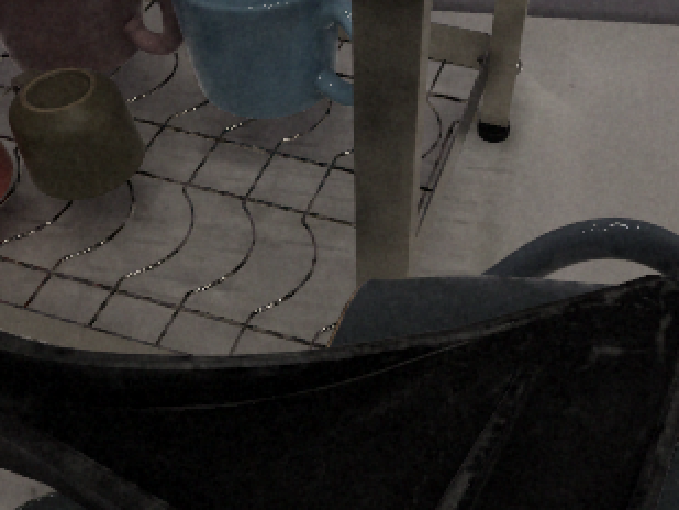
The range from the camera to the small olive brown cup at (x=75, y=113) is 45 centimeters.
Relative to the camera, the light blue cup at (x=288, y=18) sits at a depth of 45 centimeters.
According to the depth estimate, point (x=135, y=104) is 61 centimeters from the camera.
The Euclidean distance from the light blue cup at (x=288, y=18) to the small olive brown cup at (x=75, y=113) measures 13 centimeters.
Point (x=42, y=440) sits 11 centimeters from the camera.
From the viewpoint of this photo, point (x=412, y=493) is 11 centimeters away.
